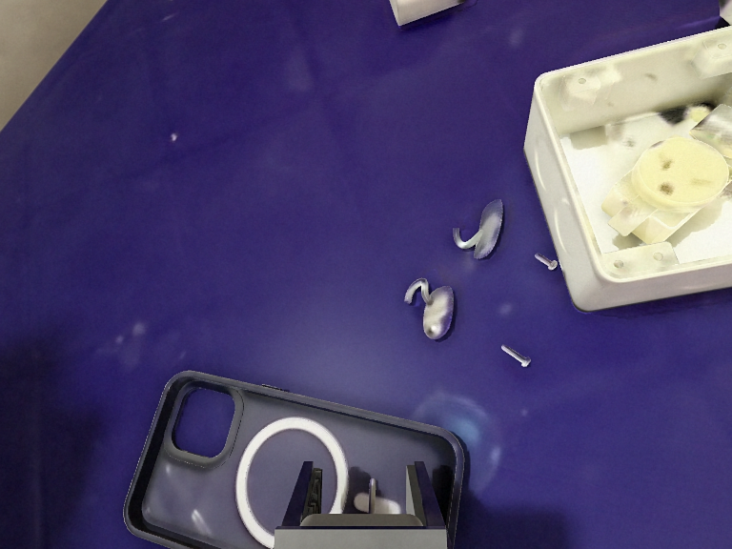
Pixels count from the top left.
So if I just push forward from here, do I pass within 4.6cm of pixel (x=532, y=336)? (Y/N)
N
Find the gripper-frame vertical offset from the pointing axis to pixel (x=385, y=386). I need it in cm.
up 2.3cm
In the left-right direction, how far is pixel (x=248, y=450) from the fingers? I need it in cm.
left 5.7cm
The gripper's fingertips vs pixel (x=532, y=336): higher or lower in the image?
lower
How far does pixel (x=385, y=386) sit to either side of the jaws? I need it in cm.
right 1.0cm
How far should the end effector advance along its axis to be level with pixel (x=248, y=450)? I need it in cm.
about 4.0cm
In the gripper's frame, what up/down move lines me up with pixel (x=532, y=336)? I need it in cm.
up 4.9cm
